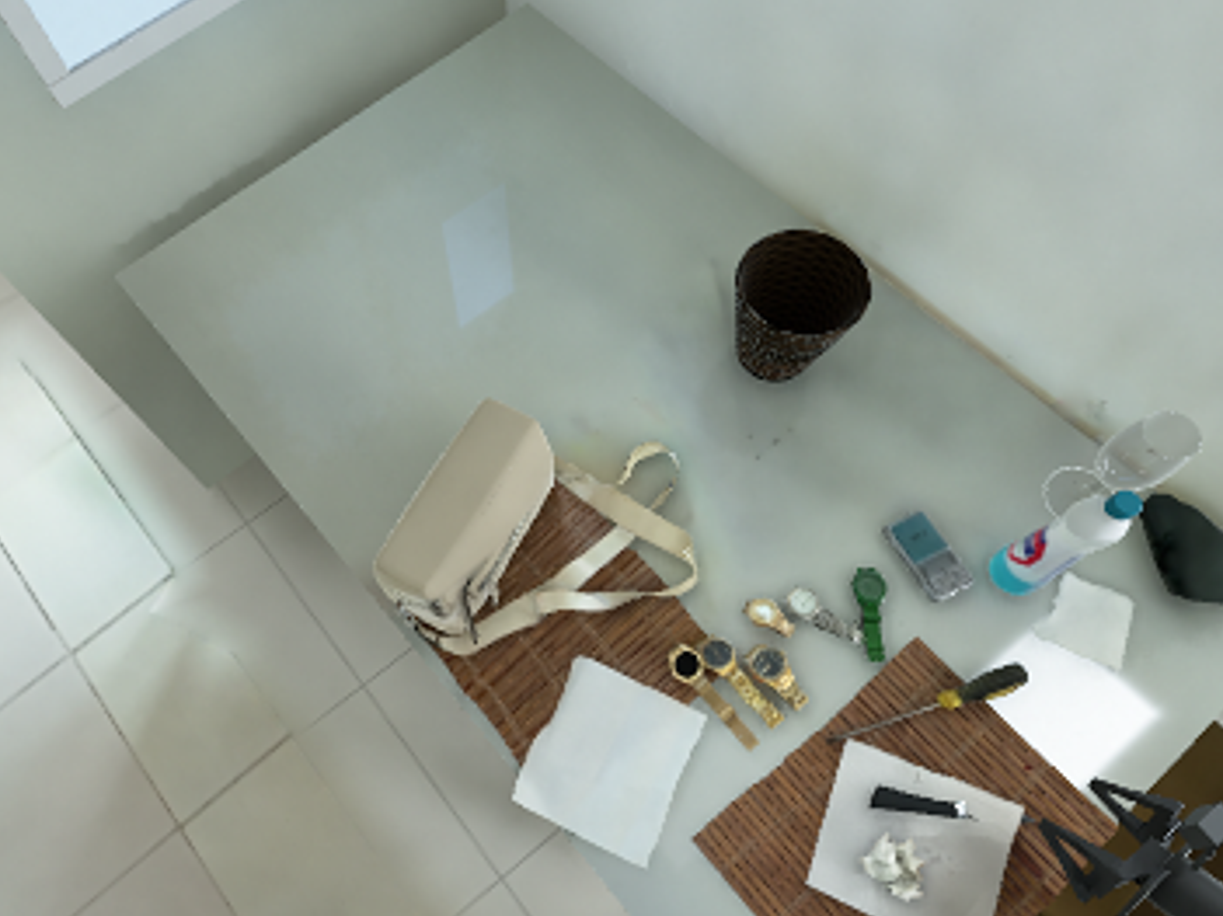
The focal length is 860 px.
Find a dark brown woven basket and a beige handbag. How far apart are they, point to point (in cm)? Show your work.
Dark brown woven basket: at (789, 318), depth ~ 133.9 cm
Beige handbag: at (451, 562), depth ~ 106.7 cm
Offset across the image ~ 62.7 cm
Depth offset = 133.9 - 106.7 = 27.2 cm
Total distance = sqrt(offset across the image**2 + depth offset**2) = sqrt(62.7**2 + 27.2**2) = 68.3 cm
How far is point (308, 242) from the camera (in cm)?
148.6
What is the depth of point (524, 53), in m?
1.615
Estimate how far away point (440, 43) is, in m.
1.689
